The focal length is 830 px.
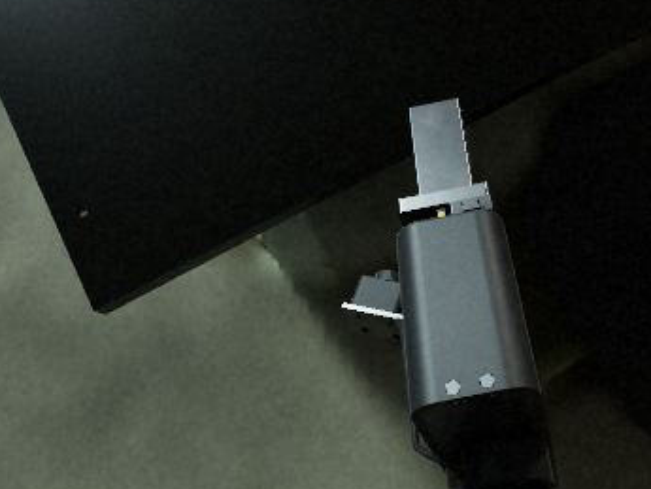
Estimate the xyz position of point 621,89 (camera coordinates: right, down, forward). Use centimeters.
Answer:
(37.9, -19.8, 101.4)

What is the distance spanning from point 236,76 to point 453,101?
132 mm

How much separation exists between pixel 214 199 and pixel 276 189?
0.031m

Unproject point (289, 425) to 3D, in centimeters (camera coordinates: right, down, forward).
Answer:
(-3.7, 21.1, 102.0)

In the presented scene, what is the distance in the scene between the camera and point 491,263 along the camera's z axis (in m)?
0.301

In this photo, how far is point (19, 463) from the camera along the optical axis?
41.74 inches

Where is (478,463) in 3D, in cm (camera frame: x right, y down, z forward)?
(5.9, 8.3, 32.0)

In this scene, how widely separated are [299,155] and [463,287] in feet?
0.538

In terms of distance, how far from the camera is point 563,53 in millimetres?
428

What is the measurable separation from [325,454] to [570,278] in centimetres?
35.4

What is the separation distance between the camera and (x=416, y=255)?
12.26 inches

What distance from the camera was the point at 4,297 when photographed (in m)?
1.110

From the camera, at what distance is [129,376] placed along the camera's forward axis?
1.064 metres

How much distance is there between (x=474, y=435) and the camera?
31.3 cm

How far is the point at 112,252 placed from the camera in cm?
44.0

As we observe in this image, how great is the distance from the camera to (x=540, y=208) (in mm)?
997
